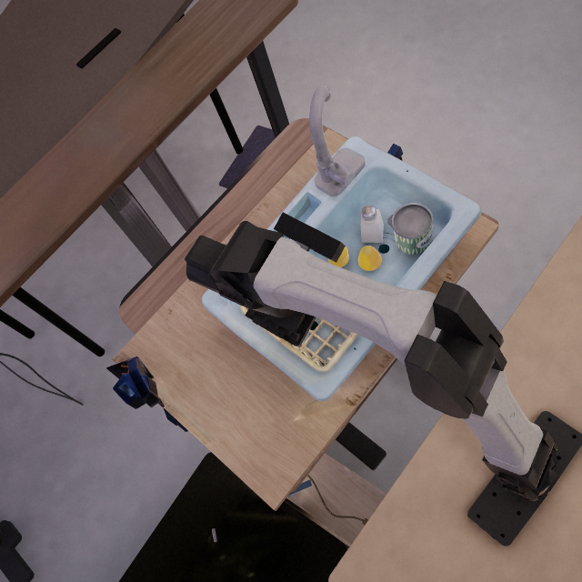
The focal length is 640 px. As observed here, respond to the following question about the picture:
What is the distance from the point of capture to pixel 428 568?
2.997 ft

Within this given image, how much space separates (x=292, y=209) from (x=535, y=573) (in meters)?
0.653

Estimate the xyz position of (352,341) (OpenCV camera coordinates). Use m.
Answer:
(0.090, 0.074, 0.939)

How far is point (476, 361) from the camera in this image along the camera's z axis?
63.3 centimetres

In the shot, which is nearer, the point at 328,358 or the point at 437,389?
the point at 437,389

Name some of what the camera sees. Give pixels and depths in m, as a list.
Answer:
- blue clamp (138, 391): 0.994 m
- gray faucet spout (316, 128): 0.950 m
- yellow toy food (366, 260): 1.030 m
- salt shaker (371, 219): 1.015 m
- yellow dish rack (332, 361): 0.928 m

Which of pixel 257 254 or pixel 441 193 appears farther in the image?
pixel 441 193

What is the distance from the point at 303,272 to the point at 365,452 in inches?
40.77

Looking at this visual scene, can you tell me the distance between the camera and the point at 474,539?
917 millimetres

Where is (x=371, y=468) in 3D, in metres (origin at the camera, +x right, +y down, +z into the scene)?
(0.198, 0.437, 1.569)

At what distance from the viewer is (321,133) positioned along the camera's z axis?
3.150 feet

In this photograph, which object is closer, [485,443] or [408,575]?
[485,443]

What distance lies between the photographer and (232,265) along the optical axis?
2.231ft

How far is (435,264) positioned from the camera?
971mm

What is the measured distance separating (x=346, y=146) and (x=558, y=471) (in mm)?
612

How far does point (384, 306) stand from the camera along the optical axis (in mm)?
614

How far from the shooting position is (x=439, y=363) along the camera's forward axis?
0.586 m

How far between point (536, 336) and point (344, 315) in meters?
0.524
